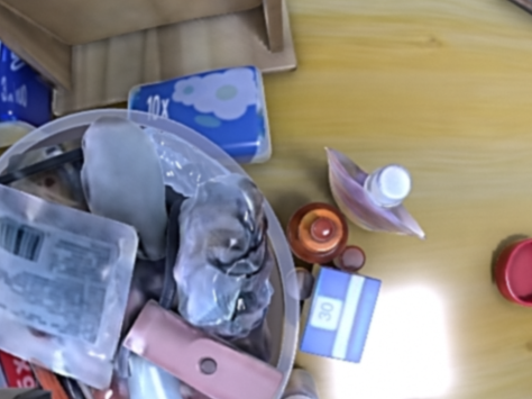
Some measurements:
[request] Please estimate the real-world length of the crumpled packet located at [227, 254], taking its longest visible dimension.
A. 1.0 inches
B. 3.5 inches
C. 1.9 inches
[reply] B.
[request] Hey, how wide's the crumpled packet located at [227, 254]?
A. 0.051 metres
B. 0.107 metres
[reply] A.
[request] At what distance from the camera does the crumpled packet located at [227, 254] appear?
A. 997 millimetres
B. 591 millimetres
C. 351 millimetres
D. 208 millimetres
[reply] D.
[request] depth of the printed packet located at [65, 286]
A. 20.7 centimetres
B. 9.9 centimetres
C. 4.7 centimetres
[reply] A.
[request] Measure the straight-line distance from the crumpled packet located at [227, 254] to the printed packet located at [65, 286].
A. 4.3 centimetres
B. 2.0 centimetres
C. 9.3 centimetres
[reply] C.
